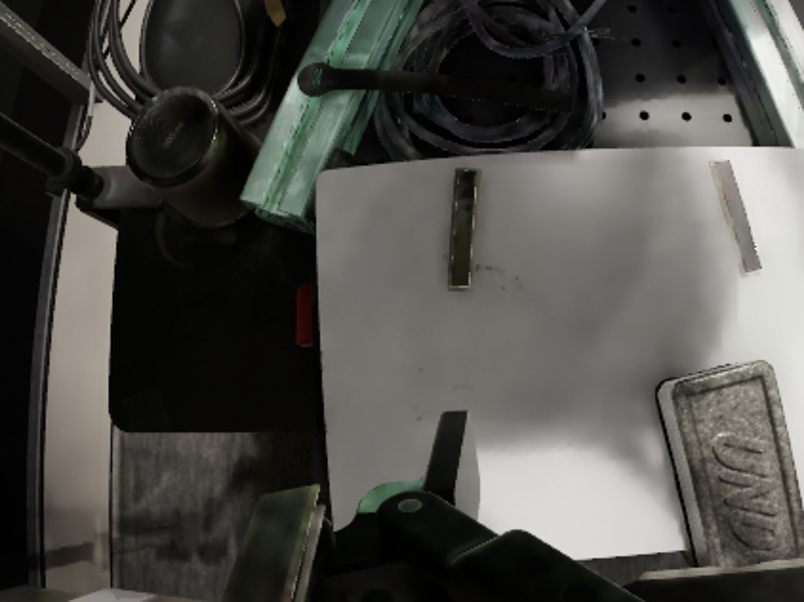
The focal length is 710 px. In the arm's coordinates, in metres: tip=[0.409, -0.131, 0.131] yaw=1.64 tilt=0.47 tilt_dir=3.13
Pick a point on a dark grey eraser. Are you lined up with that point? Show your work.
Dark grey eraser: pixel (740, 530)
Spot straight below the gripper: (587, 421)
Offset right in the image ≈ 0.065 m
Offset up in the image ≈ -0.053 m
Image right, in the arm's axes = (cos(yaw), sin(yaw)) = (cos(1.64), sin(1.64)) = (-0.069, 0.998)
Image up, in the arm's axes = (-sin(yaw), cos(yaw)) = (-0.998, -0.069)
Move = offset right × image right + offset up × image up = 0.065 × (-0.069, 0.998) + (-0.053) × (-0.998, -0.069) = (0.048, 0.069) m
New position = tip + move = (0.409, -0.131) + (0.048, 0.069) = (0.457, -0.062) m
Distance to move = √(0.048² + 0.069²) = 0.084 m
Lined up (within 0.02 m)? 0.084 ≥ 0.02, so no
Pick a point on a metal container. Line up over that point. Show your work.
Metal container: pixel (221, 153)
Spot straight below the gripper: (587, 421)
Offset right in the image ≈ -0.180 m
Offset up in the image ≈ 0.149 m
Image right, in the arm's axes = (cos(yaw), sin(yaw)) = (cos(1.64), sin(1.64)) = (-0.069, 0.998)
Image up, in the arm's axes = (-sin(yaw), cos(yaw)) = (-0.998, -0.069)
Move = offset right × image right + offset up × image up = -0.180 × (-0.069, 0.998) + 0.149 × (-0.998, -0.069) = (-0.136, -0.190) m
New position = tip + move = (0.409, -0.131) + (-0.136, -0.190) = (0.273, -0.321) m
Distance to move = √((-0.136)² + (-0.190)²) = 0.234 m
Lined up to begin with (within 0.02 m)? 0.234 ≥ 0.02, so no
